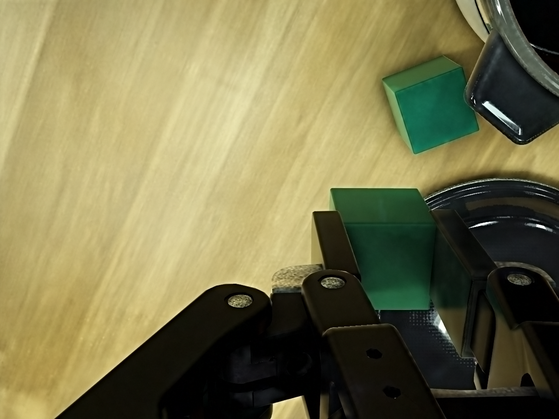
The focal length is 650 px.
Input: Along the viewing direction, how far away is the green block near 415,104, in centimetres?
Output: The depth is 23.5 centimetres.
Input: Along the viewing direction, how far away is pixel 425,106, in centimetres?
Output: The depth is 23.5 centimetres.
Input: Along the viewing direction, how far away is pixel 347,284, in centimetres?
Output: The depth is 12.5 centimetres.
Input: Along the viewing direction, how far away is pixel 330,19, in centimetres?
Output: The depth is 24.7 centimetres.
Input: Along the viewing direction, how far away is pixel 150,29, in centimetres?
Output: The depth is 24.6 centimetres.
